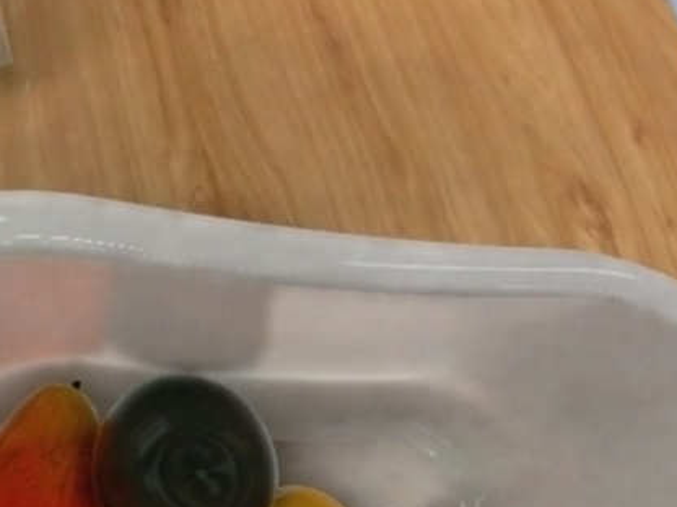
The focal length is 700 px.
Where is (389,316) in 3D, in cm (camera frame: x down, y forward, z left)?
(1.5, 16.7, -1.2)

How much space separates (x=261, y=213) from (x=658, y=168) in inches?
9.32

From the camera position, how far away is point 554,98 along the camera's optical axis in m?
0.361

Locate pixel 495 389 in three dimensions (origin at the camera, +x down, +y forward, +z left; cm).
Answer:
(4.9, 24.2, -5.5)

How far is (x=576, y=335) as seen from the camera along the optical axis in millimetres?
190

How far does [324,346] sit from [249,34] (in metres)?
0.175

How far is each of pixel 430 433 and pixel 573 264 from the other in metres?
0.150

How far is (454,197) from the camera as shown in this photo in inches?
12.81

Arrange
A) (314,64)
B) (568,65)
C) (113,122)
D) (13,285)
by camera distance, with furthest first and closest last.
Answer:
(568,65) > (314,64) > (113,122) > (13,285)

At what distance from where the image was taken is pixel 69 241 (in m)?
0.124

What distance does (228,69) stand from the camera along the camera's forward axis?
11.93 inches

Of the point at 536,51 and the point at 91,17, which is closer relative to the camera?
the point at 91,17

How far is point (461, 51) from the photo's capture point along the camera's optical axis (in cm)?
34.8

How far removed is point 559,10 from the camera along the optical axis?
1.246 feet

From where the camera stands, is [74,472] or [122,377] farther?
[122,377]

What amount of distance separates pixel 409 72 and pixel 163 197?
0.449 feet

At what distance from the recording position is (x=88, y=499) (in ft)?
0.678
